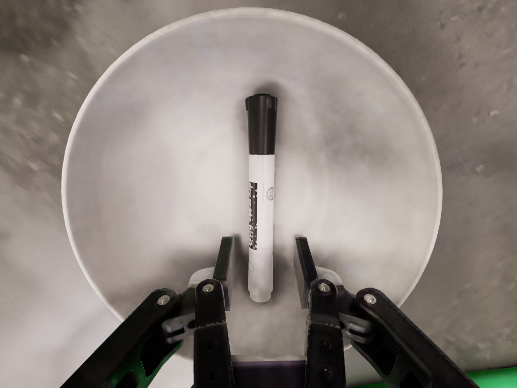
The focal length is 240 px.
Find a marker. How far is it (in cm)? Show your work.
Position in the image: (258, 171)
Edge pixels: (248, 228), (273, 228)
Size in pixels = 273 - 248 = 25 px
True size: about 1.5 cm
Depth = focal length * true size / size in pixels = 240 * 1.5 / 25 = 14.4 cm
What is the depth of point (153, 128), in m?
0.139
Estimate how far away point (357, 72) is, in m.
0.105
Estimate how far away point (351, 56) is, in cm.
9.8
